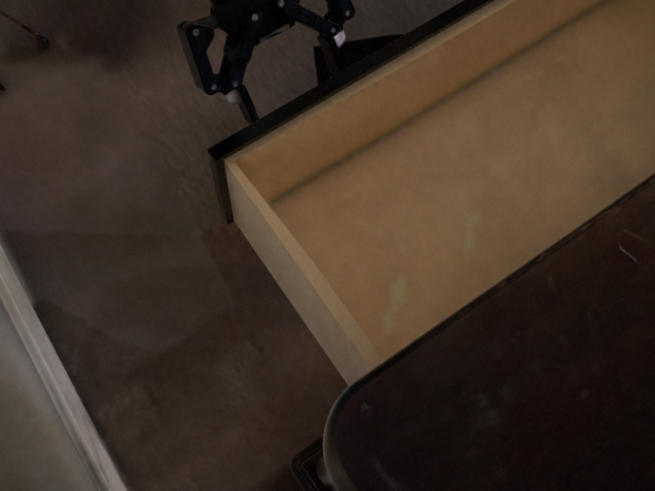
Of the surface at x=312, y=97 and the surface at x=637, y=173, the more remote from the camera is the surface at x=637, y=173.
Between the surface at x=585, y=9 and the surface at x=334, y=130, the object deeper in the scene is the surface at x=585, y=9.
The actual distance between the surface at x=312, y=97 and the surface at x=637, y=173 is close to 36.1 cm.
